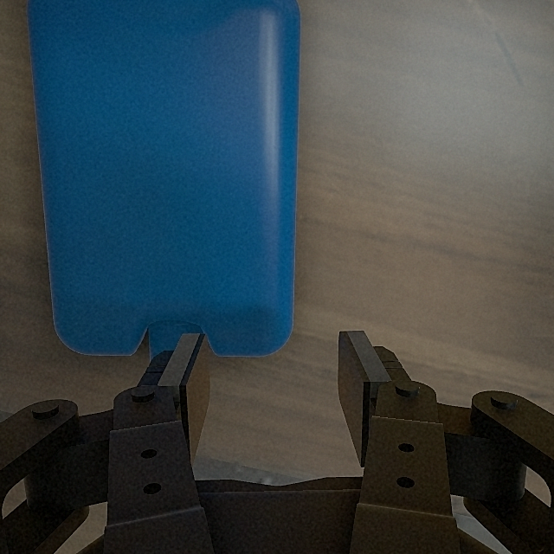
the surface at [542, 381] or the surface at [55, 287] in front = surface at [55, 287]
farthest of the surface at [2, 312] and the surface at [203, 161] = surface at [2, 312]
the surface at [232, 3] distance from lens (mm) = 167
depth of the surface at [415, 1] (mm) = 191
